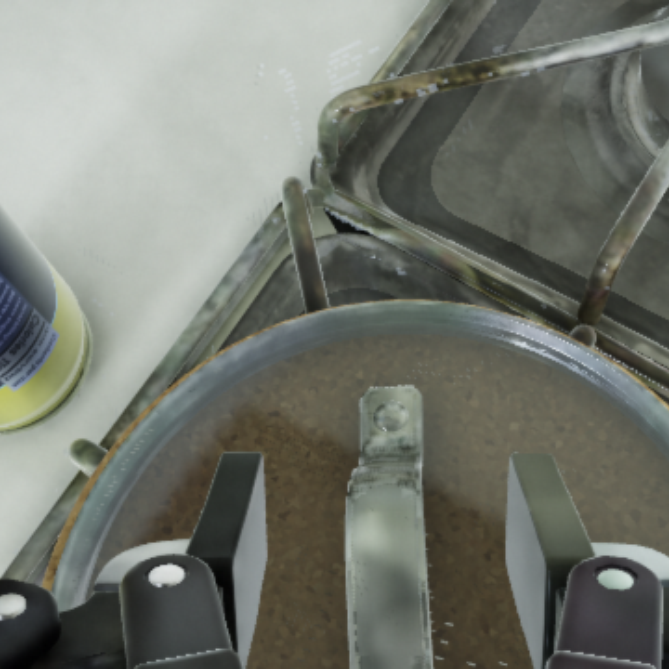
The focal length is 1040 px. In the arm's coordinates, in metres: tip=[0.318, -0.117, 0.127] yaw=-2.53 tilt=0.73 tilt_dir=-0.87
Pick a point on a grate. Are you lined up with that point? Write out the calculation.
Grate: at (288, 210)
Spot straight below the gripper: (398, 534)
Error right in the picture ≈ -0.035 m
Error up in the picture ≈ 0.107 m
Picture right, in the arm's axes = (cos(yaw), sin(yaw)) = (cos(-2.53), sin(-2.53)) = (-0.819, -0.574)
Picture up, in the arm's axes = (-sin(yaw), cos(yaw)) = (0.574, -0.819)
Move = error right · picture right + error up · picture up = -0.035 · (-0.819, -0.574) + 0.107 · (0.574, -0.819) = (0.090, -0.068) m
Goal = tip + move = (0.318, -0.117) + (0.090, -0.068) = (0.408, -0.185) m
Length of the move = √(0.090² + (-0.068)²) = 0.113 m
Lined up (within 0.02 m)? 0.113 ≥ 0.02, so no
